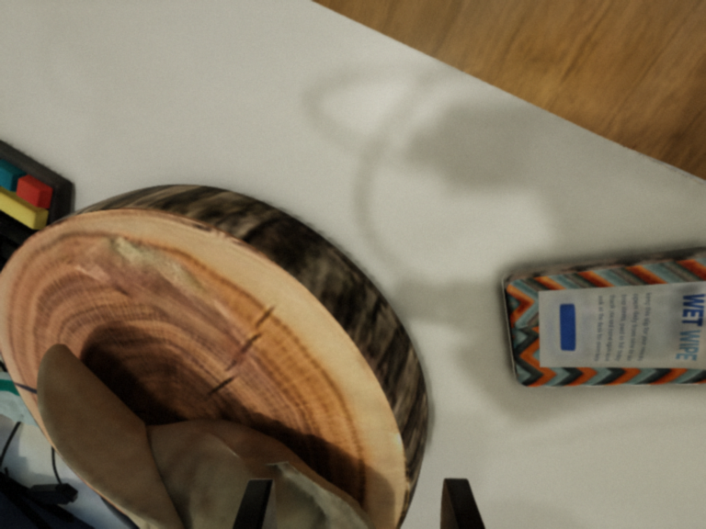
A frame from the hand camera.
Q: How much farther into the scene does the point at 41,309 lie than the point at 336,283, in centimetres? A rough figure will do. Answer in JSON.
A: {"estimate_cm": 4}
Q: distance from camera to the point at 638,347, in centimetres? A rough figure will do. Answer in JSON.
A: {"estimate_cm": 20}
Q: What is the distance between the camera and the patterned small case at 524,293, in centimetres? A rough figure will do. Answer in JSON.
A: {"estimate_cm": 20}
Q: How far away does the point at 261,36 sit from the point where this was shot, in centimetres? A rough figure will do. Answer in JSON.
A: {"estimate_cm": 20}
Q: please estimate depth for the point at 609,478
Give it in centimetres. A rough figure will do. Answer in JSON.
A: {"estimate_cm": 25}
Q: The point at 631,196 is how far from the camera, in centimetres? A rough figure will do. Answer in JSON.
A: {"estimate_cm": 18}
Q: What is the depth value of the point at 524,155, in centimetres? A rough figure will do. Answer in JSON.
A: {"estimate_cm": 19}
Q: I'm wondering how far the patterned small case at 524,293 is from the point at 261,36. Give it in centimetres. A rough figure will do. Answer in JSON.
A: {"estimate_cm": 21}
